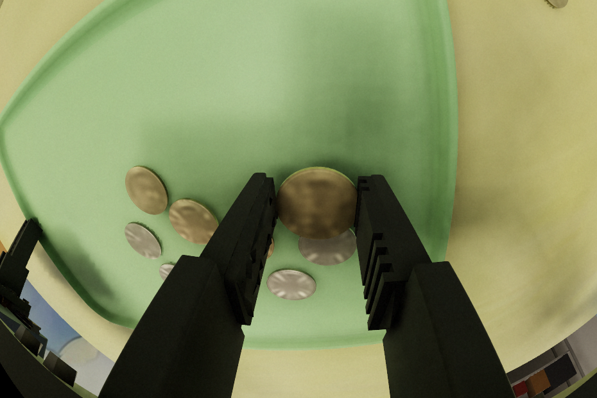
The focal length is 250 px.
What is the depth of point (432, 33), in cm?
6.1
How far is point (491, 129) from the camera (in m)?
0.079
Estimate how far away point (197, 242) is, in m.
0.102
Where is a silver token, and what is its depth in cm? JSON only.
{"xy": [298, 285], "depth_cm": 11.2}
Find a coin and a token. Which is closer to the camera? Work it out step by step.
Coin: pixel (332, 198), depth: about 6.9 cm
Token: pixel (201, 226), depth: about 9.8 cm
Compare the depths: 6.9 < 9.8
Answer: coin
